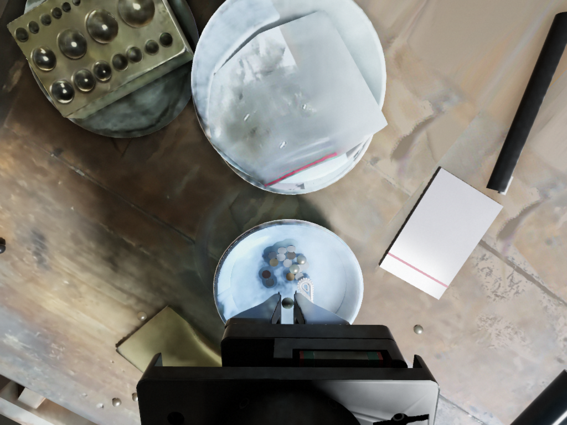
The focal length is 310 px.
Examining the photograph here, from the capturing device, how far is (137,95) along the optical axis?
0.183 meters

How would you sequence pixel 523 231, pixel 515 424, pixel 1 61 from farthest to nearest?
pixel 515 424, pixel 523 231, pixel 1 61

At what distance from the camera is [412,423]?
0.107m

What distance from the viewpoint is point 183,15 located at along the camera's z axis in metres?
0.173

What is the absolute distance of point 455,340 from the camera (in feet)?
0.756

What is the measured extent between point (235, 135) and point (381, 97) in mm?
76

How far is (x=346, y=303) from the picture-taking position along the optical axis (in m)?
0.200

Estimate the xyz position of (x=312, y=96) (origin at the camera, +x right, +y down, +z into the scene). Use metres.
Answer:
(0.015, -0.058, 0.157)

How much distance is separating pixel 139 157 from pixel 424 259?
19.8 centimetres

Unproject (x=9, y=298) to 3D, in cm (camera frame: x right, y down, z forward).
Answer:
(-19.4, 6.1, 22.2)

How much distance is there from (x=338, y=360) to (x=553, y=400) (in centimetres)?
22.6

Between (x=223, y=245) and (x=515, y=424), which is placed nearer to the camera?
(x=223, y=245)

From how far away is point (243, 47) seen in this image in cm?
15.4

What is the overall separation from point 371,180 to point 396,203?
23 mm

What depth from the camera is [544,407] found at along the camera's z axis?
0.749 feet

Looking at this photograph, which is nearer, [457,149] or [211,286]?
[457,149]

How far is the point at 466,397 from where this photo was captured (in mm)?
243

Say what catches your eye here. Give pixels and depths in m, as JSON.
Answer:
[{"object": "brass dapping block", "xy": [68, 43], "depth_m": 0.166}, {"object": "black rod", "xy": [540, 68], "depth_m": 0.177}]
